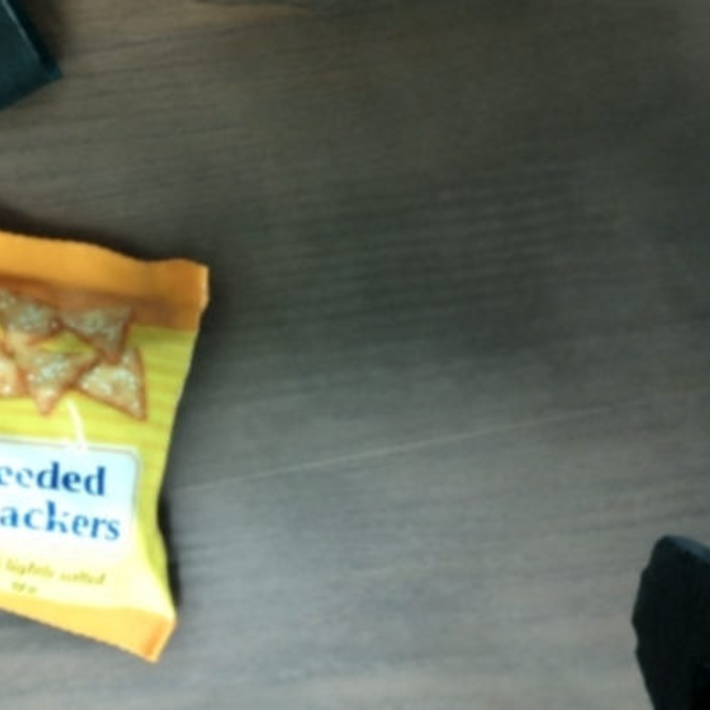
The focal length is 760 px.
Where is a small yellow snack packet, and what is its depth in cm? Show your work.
Position in the image: (23, 347)
Opposite edges: (7, 610), (66, 241)
Span in pixels = √((66 - 7)² + (610 - 241)²) = 374 px
Actual span ≈ 7.8 cm
Depth = focal length × actual span / span in pixels = 760 × 7.8 / 374 = 15.9 cm
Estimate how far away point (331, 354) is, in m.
0.174
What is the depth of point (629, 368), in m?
0.172
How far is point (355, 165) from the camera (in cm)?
17.9
